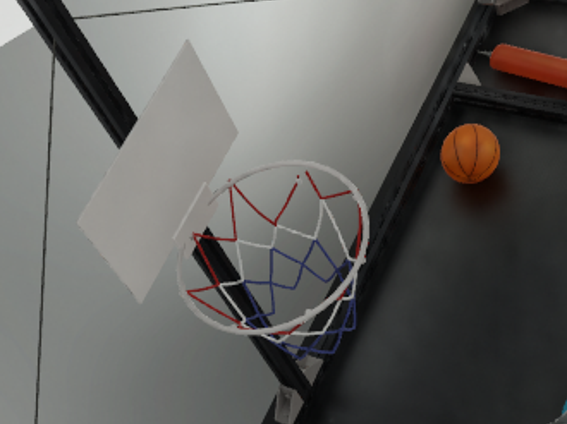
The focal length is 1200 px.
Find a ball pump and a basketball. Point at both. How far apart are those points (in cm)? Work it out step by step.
Ball pump: pixel (548, 66), depth ≈ 139.5 cm
Basketball: pixel (459, 155), depth ≈ 133.3 cm
Difference across the image ≈ 16.0 cm
Depth difference = 139.5 - 133.3 = 6.2 cm
Straight-line distance = √(difference across the image² + depth difference²) = √(16.0² + 6.2²) = 17.2 cm
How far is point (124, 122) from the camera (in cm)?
91.1
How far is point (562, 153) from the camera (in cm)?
135.7
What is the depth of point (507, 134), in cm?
139.8
